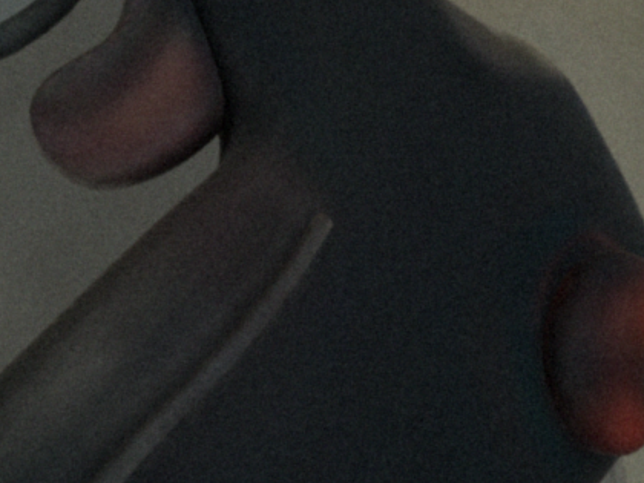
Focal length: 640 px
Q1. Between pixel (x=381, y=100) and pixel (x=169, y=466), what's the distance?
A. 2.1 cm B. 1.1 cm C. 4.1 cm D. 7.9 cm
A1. C

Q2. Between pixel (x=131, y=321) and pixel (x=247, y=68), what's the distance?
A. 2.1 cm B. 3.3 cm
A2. B

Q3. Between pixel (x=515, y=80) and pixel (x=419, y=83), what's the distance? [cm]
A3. 1.6 cm

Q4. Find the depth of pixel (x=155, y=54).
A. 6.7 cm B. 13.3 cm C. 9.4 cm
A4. A

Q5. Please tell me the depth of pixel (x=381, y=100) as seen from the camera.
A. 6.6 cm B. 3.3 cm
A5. A

